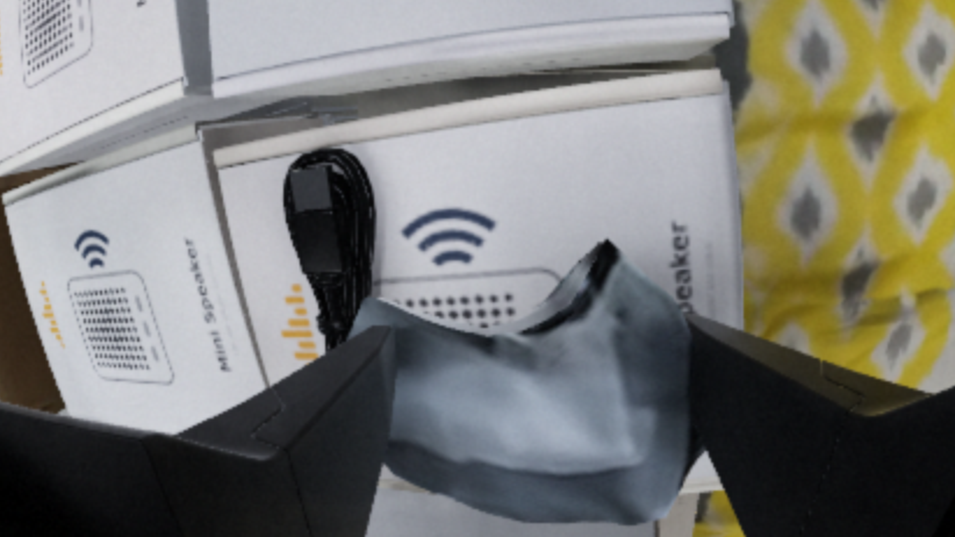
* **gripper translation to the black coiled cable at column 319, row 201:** Left by 53 mm / up by 18 mm / forward by 50 mm.
